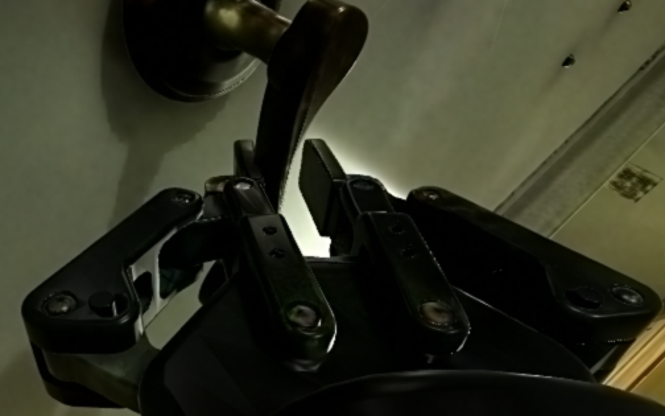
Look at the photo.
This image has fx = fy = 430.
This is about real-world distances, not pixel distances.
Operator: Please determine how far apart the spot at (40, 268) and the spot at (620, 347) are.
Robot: As the crow flies, the spot at (40, 268) to the spot at (620, 347) is 183 mm.
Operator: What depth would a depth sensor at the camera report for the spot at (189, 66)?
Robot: From the viewpoint of this photo, the spot at (189, 66) is 136 mm away.
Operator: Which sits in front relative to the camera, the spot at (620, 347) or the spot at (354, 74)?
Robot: Looking at the spot at (620, 347) and the spot at (354, 74), what sits nearer the lens is the spot at (620, 347).
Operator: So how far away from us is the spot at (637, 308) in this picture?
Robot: The spot at (637, 308) lies at roughly 105 mm from the camera.
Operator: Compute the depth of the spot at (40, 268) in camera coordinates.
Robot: The z-distance from the camera to the spot at (40, 268) is 150 mm.
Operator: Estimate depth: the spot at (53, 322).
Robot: Relative to the camera, the spot at (53, 322) sits at a depth of 68 mm.
